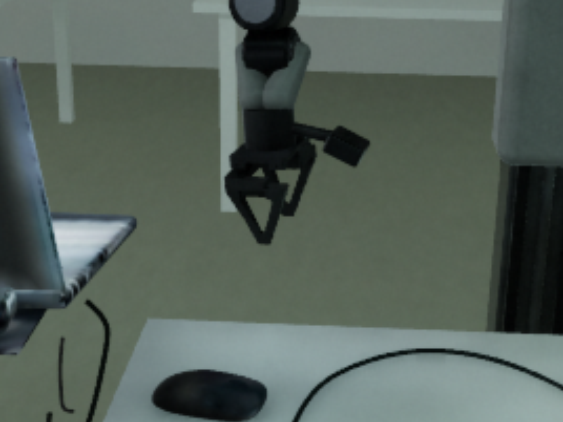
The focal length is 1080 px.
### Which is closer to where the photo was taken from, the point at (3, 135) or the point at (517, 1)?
The point at (3, 135)

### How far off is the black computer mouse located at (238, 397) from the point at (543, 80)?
Approximately 51.6 cm

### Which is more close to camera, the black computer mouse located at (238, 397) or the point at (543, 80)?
The black computer mouse located at (238, 397)

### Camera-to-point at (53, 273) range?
Approximately 97.0 cm

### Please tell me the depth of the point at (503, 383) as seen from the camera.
Approximately 114.2 cm

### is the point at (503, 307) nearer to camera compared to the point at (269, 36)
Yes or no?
No

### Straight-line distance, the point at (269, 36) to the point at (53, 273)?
Approximately 36.9 cm

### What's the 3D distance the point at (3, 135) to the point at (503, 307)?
Approximately 83.3 cm

